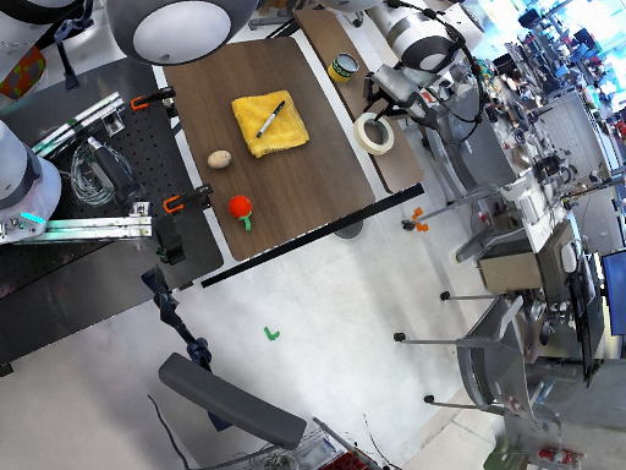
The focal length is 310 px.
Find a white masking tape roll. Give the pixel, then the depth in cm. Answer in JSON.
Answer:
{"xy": [367, 143], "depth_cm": 73.2}

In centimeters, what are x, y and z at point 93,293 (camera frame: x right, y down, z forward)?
(-44.4, 11.8, 51.4)

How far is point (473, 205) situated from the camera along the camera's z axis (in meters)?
2.182

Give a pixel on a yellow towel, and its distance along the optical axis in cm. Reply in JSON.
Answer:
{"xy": [283, 127], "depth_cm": 79.9}

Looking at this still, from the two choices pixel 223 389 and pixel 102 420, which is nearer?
pixel 223 389

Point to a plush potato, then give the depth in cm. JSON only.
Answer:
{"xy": [215, 158], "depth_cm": 70.1}

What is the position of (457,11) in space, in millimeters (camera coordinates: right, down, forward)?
(234, -360, 373)

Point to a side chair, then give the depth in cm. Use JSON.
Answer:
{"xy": [503, 353], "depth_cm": 108.7}

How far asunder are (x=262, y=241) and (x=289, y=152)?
25.6 centimetres

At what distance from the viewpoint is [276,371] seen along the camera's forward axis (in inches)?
54.74

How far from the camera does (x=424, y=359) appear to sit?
5.749 feet

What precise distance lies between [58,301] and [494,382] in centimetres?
161.9

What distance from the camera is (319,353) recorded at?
1.493 metres

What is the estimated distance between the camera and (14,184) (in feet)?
1.037

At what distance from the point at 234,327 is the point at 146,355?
0.432m

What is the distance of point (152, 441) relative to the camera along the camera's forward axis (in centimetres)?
108.3

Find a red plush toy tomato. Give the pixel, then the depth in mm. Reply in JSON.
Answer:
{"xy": [239, 203], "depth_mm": 687}

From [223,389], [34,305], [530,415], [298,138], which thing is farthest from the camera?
[530,415]

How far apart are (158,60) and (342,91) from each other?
0.669 meters

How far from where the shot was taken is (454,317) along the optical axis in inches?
75.05

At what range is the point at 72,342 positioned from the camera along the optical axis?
1.032m

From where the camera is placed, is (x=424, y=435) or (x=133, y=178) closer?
(x=133, y=178)
